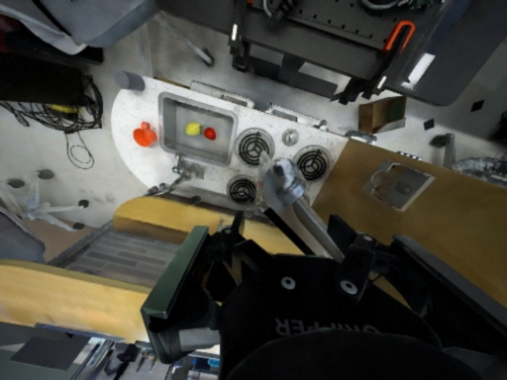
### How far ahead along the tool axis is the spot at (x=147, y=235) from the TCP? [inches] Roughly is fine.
The spot at (x=147, y=235): 6 in.

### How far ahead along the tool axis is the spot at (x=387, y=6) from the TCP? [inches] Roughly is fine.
The spot at (x=387, y=6): 6 in.

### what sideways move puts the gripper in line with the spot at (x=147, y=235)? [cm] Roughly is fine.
32 cm left, roughly.

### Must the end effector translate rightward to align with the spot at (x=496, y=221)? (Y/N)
Y.

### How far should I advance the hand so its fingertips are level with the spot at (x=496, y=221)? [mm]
It's 13 mm.

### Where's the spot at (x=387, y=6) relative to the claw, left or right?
Easy: right.

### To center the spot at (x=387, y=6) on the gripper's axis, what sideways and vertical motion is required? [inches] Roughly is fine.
The gripper should go 6 in right and 11 in up.

